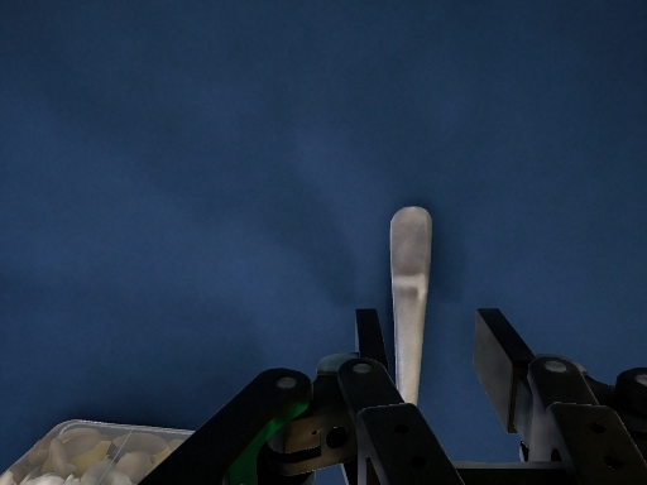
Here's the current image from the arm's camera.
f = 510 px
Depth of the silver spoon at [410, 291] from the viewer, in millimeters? 175 mm
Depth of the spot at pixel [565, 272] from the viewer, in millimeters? 180 mm
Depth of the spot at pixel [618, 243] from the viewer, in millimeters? 177 mm
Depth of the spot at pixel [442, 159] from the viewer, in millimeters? 164 mm
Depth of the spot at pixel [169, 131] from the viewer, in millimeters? 160 mm
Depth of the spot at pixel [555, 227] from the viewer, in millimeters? 174 mm
